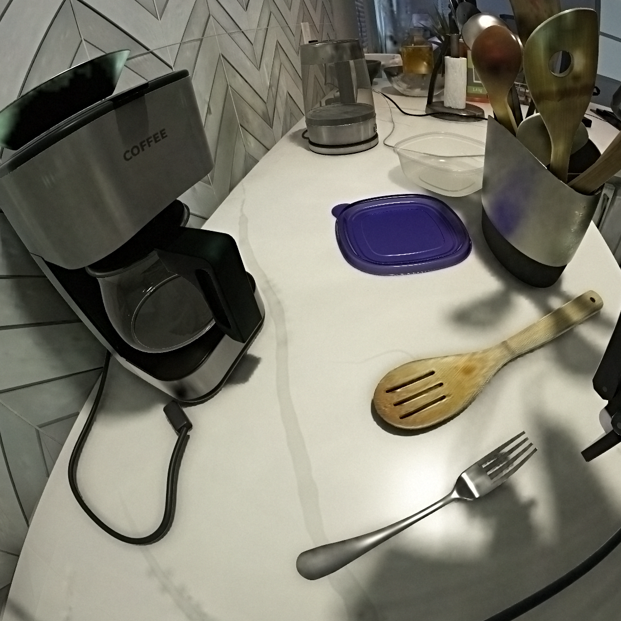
Seen from the camera, the purple lid located at (432, 228) lies at a depth of 412 millimetres.
The range from the camera to the glass kettle located at (335, 96) is 539 millimetres.
The vector from the purple lid located at (432, 228) to the glass kettle located at (335, 96) has a length of 342 millimetres.
Measured from the camera, the silver fork located at (316, 560) is 186 millimetres away.
Of the two, the dark cable located at (503, 617) and the spot at (333, 491), the one nearest the camera is the dark cable located at (503, 617).
Straight-line distance, the spot at (148, 421) to the spot at (379, 304): 262 millimetres.
Looking through the camera, the steel utensil holder located at (513, 202) is about 280 millimetres away.
The direct distance between the dark cable located at (503, 617) and the steel utensil holder located at (513, 202) works out to 341 millimetres.
